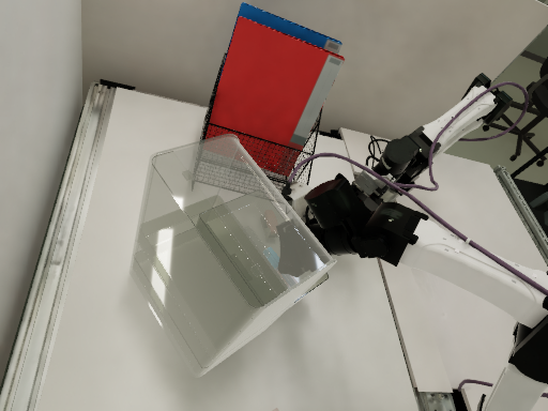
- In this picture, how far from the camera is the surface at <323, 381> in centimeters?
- The surface at <323, 381> lies at roughly 74.3 cm from the camera.
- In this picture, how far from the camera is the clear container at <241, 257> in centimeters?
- The clear container at <241, 257> lies at roughly 45.8 cm from the camera.
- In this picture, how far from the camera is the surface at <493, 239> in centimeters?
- The surface at <493, 239> lies at roughly 122.4 cm from the camera.
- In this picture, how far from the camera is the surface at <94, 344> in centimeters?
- The surface at <94, 344> lies at roughly 63.4 cm from the camera.
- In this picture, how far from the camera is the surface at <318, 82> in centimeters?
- The surface at <318, 82> lies at roughly 82.8 cm from the camera.
